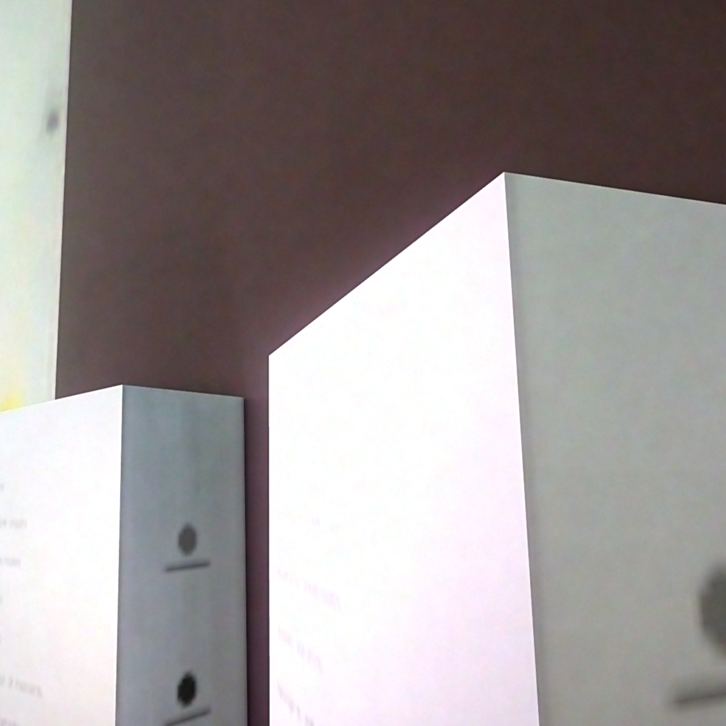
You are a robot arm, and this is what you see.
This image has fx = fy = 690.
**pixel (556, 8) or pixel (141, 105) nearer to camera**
Pixel (556, 8).

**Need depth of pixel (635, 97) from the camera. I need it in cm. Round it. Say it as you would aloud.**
Twelve centimetres.

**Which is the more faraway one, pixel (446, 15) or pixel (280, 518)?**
Pixel (446, 15).

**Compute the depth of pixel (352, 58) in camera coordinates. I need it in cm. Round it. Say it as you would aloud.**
Sixteen centimetres.

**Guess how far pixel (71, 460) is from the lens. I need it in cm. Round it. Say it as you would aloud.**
Fifteen centimetres.

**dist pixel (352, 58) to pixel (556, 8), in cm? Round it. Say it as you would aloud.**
Five centimetres.

